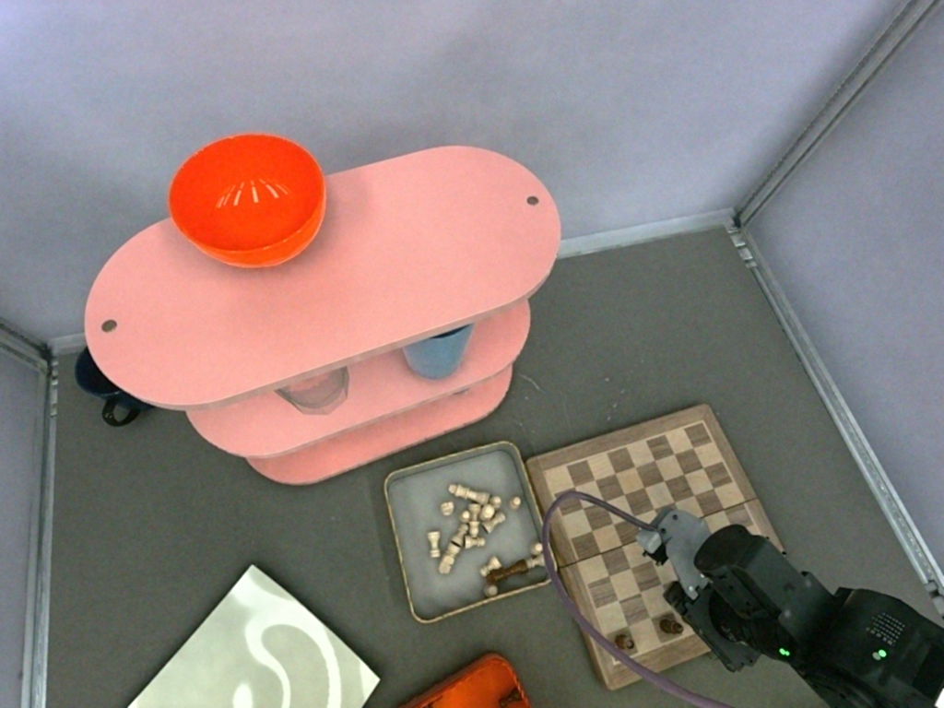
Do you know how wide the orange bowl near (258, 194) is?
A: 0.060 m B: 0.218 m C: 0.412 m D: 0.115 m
D: 0.115 m
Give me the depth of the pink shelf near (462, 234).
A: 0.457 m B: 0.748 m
A: 0.457 m
